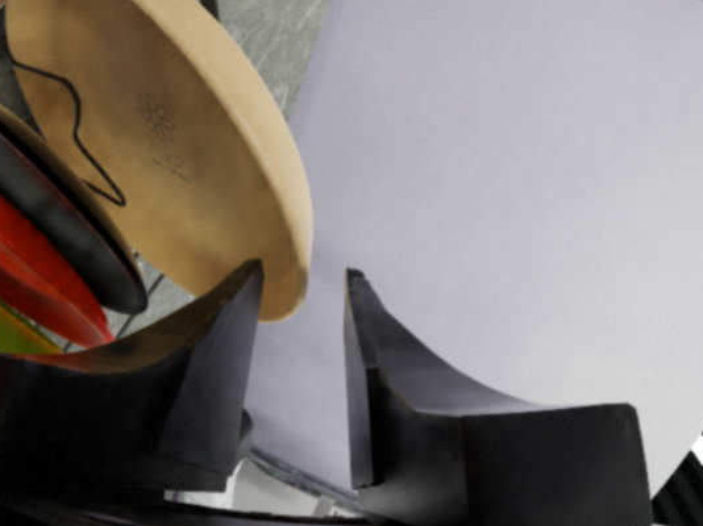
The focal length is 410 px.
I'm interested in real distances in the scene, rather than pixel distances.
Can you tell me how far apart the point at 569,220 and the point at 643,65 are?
26.7 cm

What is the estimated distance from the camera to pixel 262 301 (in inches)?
7.81

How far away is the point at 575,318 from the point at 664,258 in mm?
170

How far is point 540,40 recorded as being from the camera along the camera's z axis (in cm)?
48.1

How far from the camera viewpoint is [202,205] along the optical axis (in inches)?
7.78

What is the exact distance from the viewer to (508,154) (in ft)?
1.740

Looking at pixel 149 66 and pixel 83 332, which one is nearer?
pixel 149 66

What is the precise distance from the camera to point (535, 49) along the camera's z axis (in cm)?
48.6

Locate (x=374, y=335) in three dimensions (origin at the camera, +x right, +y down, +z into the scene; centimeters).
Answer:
(0.5, 1.6, 9.0)

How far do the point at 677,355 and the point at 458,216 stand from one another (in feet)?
1.447

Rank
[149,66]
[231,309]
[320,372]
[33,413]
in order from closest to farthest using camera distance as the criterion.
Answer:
[33,413] → [231,309] → [149,66] → [320,372]

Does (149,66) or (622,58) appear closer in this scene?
(149,66)

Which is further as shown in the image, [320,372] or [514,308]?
[320,372]

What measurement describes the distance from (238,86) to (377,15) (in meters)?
0.549

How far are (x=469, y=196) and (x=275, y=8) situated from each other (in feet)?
1.166

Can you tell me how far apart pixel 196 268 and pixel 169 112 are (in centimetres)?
10.8

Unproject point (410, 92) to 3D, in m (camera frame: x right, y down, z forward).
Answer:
(0.085, -0.243, 0.548)

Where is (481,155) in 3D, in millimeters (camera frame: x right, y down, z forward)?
(182, -149, 541)

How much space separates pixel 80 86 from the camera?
6.79 inches

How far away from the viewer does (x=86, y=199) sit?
10.8 cm

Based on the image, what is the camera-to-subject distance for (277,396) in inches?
27.96

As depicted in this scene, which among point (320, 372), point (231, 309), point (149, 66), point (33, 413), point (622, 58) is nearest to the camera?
point (33, 413)

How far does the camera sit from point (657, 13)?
1.366 feet
